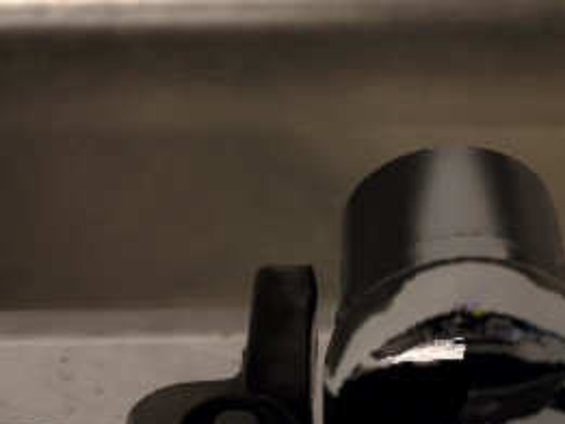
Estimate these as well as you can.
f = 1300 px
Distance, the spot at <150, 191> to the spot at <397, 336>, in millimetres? approximately 266 mm
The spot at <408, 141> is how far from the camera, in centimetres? approximately 38.4 cm
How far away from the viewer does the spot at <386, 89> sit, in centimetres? approximately 40.5 cm
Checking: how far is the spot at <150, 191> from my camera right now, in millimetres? approximately 368 mm
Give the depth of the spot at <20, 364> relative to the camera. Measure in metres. approximately 0.313 m
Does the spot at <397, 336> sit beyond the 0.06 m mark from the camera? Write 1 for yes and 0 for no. 1
